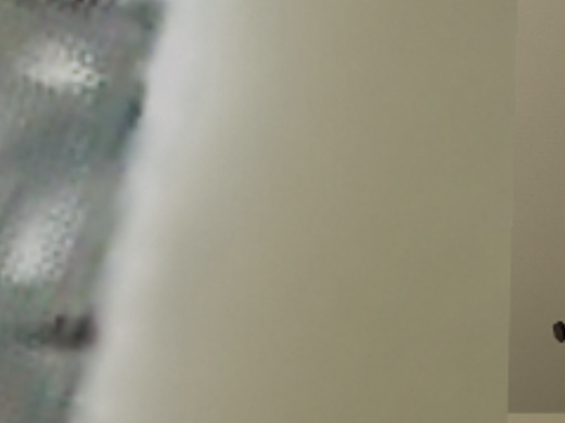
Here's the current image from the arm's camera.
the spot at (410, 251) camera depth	0.165 m.
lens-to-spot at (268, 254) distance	0.164 m.
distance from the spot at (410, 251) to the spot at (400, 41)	0.025 m.
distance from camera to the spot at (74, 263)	0.162 m.
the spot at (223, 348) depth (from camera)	0.165 m.
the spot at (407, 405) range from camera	0.168 m.
